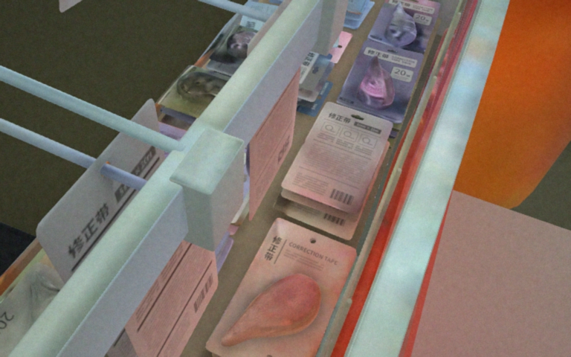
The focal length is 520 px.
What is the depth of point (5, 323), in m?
0.464
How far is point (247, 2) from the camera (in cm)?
81.4
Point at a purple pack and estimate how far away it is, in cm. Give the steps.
Location: (378, 76)
Edges: (350, 69), (412, 89)
Apparent span = √((412 − 350)² + (89 − 69)²) = 65 px
Physical span ≈ 8.6 cm
Depth = focal length × physical span / apparent span = 520 × 8.6 / 65 = 68.8 cm
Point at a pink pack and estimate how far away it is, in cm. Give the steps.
Location: (275, 282)
Edges: (240, 283), (329, 319)
Apparent span = √((329 − 240)² + (319 − 283)²) = 96 px
Physical span ≈ 9.2 cm
Depth = focal length × physical span / apparent span = 520 × 9.2 / 96 = 49.8 cm
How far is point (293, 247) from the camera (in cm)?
53.8
